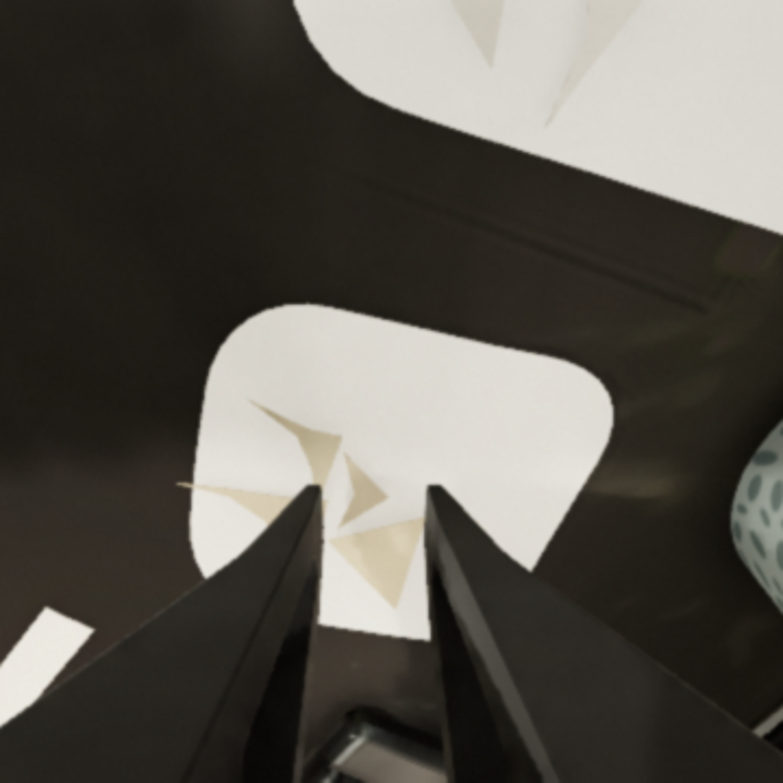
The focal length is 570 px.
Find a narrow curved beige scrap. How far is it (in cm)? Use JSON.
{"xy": [312, 442], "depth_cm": 12.0}
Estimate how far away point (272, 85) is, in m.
0.09
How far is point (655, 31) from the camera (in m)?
0.09
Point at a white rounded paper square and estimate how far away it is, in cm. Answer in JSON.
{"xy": [390, 401], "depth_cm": 11.8}
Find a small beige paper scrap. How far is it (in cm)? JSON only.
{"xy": [359, 503], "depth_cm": 12.8}
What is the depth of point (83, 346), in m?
0.11
